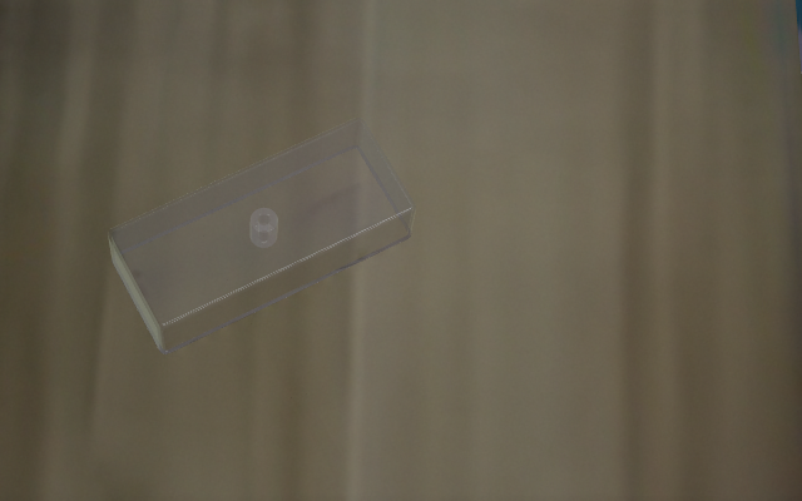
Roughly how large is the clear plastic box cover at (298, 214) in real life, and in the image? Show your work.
Physical span ≈ 9.4 cm
Edges: (130, 295), (394, 169)
Apparent span = √((394 − 130)² + (295 − 169)²) = 293 px
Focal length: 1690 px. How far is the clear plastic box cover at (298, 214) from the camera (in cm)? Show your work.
Distance from the camera = focal length × physical span / apparent span = 1690 × 9.4 / 293 = 54.2 cm
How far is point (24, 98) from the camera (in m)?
0.570
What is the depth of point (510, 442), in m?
0.535
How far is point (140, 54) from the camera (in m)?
0.581
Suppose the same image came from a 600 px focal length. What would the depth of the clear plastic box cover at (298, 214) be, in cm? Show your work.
Distance from the camera = focal length × physical span / apparent span = 600 × 9.4 / 293 = 19.2 cm
